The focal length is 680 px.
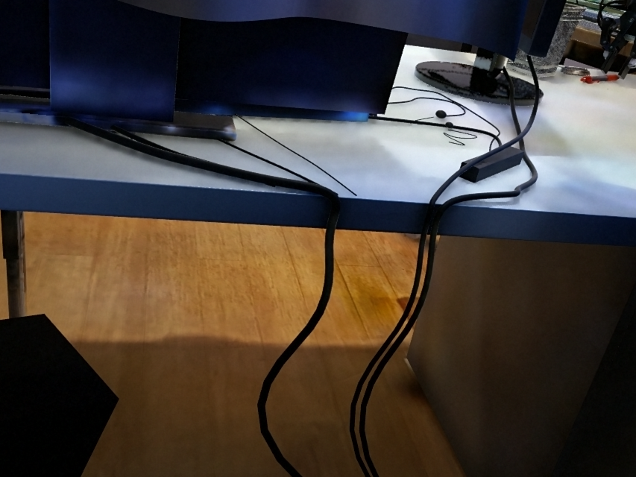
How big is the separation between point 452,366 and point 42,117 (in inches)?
40.17

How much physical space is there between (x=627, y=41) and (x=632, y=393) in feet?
2.27

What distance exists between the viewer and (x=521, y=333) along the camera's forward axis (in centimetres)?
116.0

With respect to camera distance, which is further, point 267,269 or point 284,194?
point 267,269

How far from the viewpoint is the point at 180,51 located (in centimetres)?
63.7

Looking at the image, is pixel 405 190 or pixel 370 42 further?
pixel 370 42

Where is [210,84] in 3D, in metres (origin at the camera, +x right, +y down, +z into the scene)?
(-0.105, -0.150, 0.660)

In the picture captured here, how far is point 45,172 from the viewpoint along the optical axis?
53.0cm

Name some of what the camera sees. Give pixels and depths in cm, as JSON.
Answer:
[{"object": "black cables", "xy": [498, 159], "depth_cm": 69.4}, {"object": "small bin", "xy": [569, 19], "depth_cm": 116.4}]

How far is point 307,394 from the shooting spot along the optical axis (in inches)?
58.01

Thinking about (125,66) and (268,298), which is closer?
(125,66)

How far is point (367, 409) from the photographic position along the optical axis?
4.797 ft

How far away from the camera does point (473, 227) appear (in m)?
0.62

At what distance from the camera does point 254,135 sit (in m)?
0.69

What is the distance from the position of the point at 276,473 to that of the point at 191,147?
0.82 m

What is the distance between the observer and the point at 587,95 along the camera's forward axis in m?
1.15

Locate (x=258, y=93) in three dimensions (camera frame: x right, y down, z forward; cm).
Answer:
(-6.0, -14.5, 67.7)

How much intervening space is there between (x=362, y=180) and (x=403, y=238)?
1.65m
